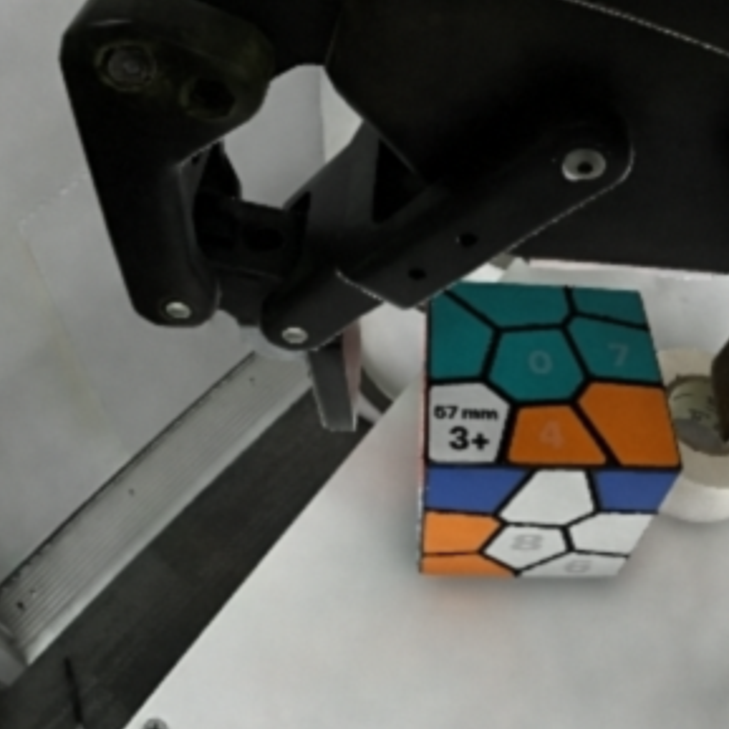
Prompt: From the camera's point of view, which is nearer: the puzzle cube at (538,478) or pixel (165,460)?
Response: The puzzle cube at (538,478)

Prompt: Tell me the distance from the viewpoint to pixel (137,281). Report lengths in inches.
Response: 4.0 inches

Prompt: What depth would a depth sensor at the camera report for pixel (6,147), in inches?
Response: 27.6 inches

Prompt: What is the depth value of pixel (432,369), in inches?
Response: 6.3 inches

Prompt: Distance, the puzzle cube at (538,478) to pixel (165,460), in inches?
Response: 43.4 inches

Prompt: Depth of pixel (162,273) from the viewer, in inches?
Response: 4.0 inches

